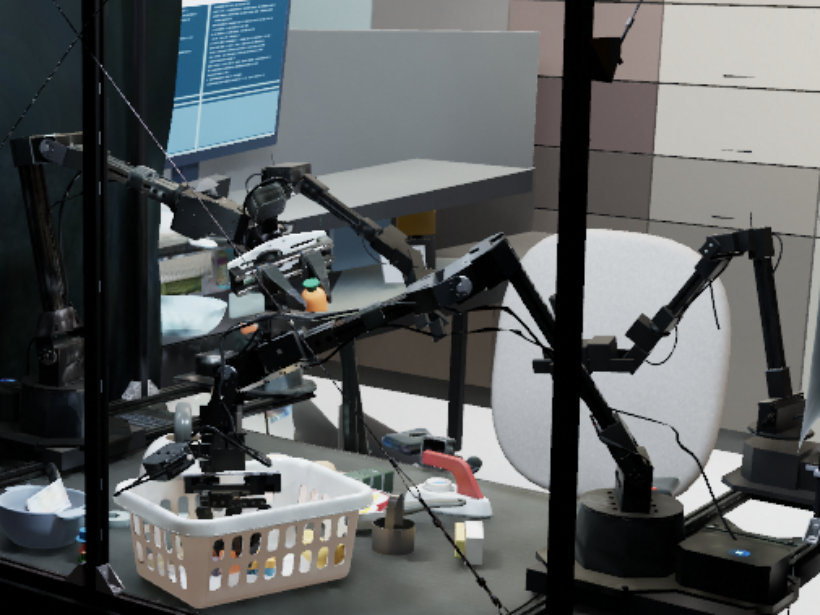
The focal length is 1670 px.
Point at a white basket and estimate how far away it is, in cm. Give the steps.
Position in the image: (194, 575)
Edge pixels: (134, 553), (373, 502)
Apparent span = √((373 − 134)² + (553 − 502)²) = 244 px
True span ≈ 29.8 cm
Distance = focal length × true span / apparent span = 1670 × 29.8 / 244 = 204.0 cm
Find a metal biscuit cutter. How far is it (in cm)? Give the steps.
Position in the image: (395, 537)
Edge pixels: (393, 492), (393, 554)
Apparent span = 554 − 492 = 62 px
True span ≈ 8.0 cm
Distance = focal length × true span / apparent span = 1670 × 8.0 / 62 = 215.5 cm
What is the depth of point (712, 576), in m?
1.905
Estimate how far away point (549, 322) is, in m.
1.931
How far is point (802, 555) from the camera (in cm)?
212.0
